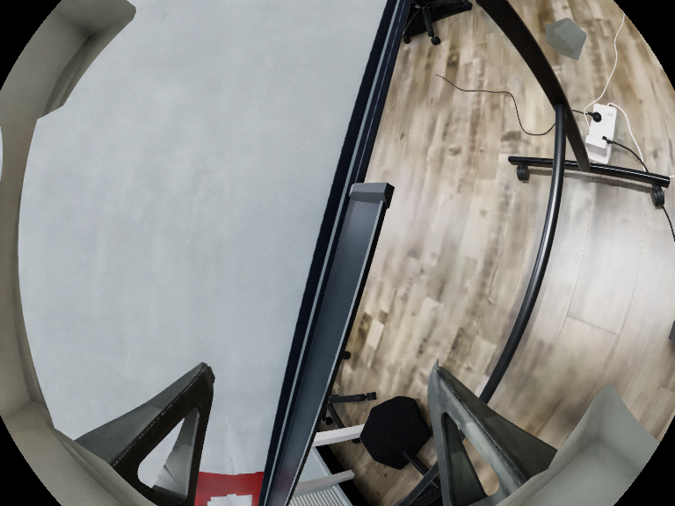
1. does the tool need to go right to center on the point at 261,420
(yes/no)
no
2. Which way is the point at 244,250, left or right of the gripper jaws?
left
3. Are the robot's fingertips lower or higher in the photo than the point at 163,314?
lower
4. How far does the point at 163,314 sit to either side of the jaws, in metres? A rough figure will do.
left 0.10 m
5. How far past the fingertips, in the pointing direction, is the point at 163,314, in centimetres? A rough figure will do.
4 cm
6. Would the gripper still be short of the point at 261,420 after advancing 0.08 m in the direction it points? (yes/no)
no
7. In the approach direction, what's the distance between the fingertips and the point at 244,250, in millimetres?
66 mm
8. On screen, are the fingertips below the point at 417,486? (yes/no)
no
